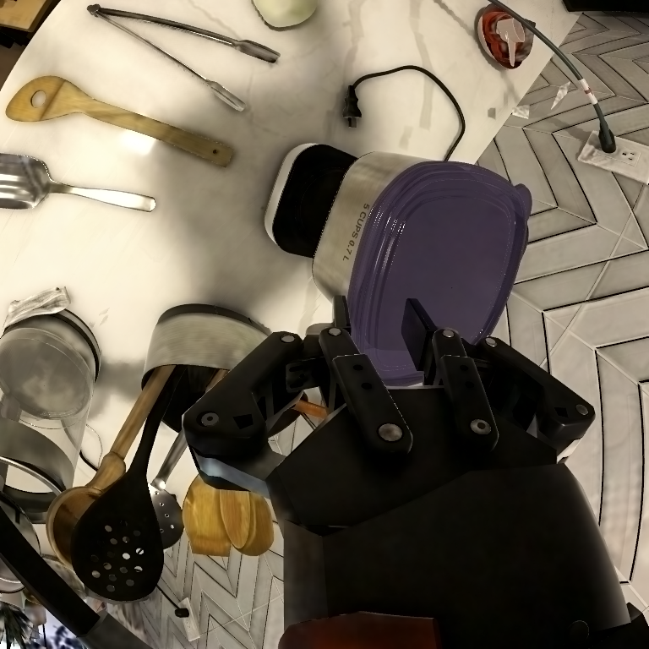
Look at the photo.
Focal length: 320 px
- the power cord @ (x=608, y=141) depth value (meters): 0.275
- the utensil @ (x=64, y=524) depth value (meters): 0.168
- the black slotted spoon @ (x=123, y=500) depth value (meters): 0.207
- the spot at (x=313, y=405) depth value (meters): 0.413
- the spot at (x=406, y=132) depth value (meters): 0.412
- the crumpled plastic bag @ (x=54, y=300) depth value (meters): 0.311
